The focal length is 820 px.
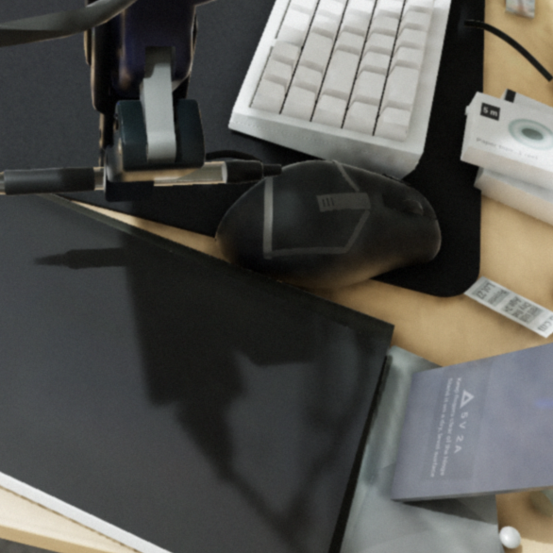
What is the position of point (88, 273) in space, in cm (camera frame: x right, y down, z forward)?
(-9.4, -0.2, 40.6)

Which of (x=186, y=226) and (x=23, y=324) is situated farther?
(x=186, y=226)

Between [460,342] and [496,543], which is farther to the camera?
[460,342]

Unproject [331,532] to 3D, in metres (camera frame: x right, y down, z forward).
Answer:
(0.024, 0.111, 0.366)

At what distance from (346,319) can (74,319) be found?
0.146 m

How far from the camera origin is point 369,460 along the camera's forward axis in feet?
1.327

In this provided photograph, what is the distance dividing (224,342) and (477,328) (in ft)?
0.516

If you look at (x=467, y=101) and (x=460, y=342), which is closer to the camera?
(x=460, y=342)

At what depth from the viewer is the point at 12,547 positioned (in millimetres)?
1064

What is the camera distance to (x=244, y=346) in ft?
1.326

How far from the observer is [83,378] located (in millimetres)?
376

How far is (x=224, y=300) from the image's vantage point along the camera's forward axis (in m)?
0.416

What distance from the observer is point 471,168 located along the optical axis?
0.535 m

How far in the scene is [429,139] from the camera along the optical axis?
0.541 m

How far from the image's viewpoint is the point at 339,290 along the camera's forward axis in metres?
0.469

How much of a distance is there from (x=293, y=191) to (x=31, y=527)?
8.34 inches

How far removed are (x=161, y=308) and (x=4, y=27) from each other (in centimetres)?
26.6
